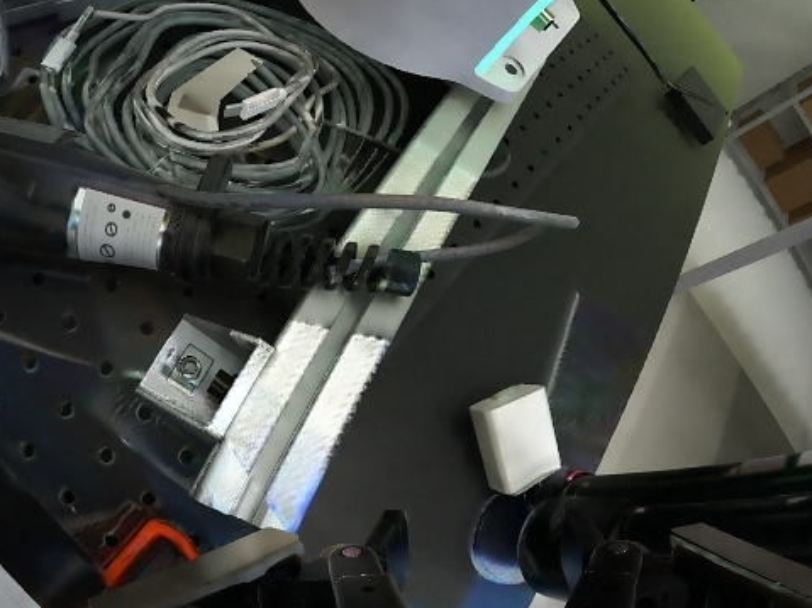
- which direction should the robot hand go, and how much, to face the surface at (209, 109) straight on
In cm, please. No need to be exact.
= left by 14, then up by 18
- sideways offset the surface at (204, 375) vs gripper
In cm, please. No need to be exact.
= left by 11
- Give the two-axis move, ignoring depth, that centers the gripper on the white charger. In cm, please. No need to be exact.
= right by 1, then up by 3
- What would it take, sideways and vertically, for the arm to point at the surface at (324, 453)? In cm, please. No need to be exact.
= left by 6, then up by 3
- Guess how far the white charger is from the lens. In cm, please. No need to be exact. Number only.
= 24
